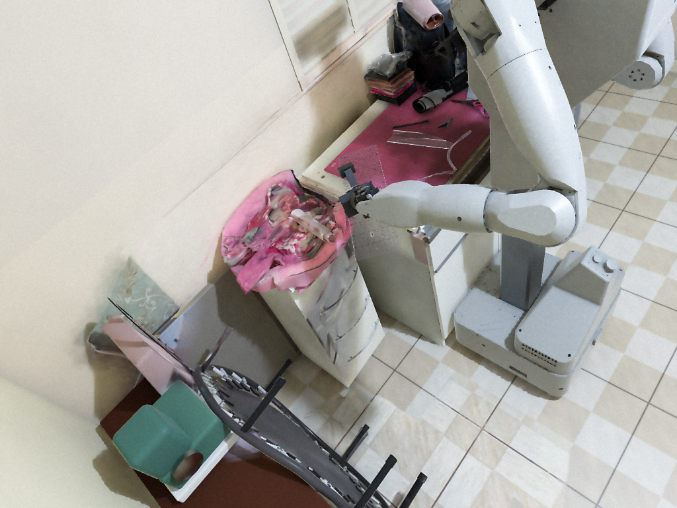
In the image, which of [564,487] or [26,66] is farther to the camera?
[564,487]

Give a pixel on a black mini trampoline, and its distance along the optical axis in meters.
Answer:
(324,475), 1.538 meters

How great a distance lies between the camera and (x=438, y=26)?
1.680m

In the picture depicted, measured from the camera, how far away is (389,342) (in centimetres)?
223.7

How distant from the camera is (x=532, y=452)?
1.791 m

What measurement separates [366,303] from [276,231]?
54.7 cm

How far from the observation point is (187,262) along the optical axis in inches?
63.61

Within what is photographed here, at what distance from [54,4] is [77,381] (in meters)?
1.075

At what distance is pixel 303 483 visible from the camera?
1.208 metres

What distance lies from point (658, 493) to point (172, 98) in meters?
2.062

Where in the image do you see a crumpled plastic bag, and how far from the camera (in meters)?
[384,62], 1.817 meters

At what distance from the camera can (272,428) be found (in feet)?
5.244

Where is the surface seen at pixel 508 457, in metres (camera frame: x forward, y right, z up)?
(1.803, 0.658, -0.789)

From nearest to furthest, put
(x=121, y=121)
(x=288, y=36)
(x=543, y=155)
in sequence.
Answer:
(x=543, y=155)
(x=121, y=121)
(x=288, y=36)

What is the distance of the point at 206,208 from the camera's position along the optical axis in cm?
158.4

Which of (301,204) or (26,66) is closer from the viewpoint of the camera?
(26,66)

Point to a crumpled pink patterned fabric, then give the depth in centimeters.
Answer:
(266, 238), 162.5 centimeters

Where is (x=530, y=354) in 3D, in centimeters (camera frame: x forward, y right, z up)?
(173.3, 71.7, -37.6)

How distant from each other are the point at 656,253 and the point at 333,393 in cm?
163.7

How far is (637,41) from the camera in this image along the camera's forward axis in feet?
2.893
